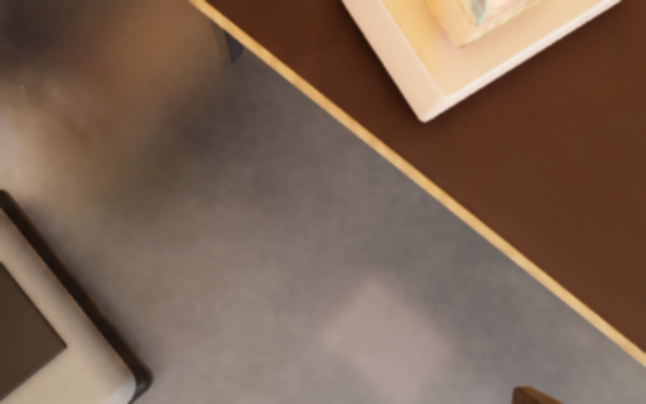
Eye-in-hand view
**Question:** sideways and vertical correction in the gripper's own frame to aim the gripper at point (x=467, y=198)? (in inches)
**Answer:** The gripper should go 3.6in right and 0.8in down.

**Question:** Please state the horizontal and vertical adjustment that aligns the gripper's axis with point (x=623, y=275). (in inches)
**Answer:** Shift 6.5in right and 2.2in down.

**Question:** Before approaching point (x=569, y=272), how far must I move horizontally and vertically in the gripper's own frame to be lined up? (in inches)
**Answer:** You'd move 5.5in right and 2.1in down.

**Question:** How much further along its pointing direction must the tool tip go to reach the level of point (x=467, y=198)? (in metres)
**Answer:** About 0.171m.

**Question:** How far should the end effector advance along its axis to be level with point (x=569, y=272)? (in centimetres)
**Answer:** That'd be 15.5cm.

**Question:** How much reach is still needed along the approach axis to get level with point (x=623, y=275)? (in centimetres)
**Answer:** 15.4cm ahead.

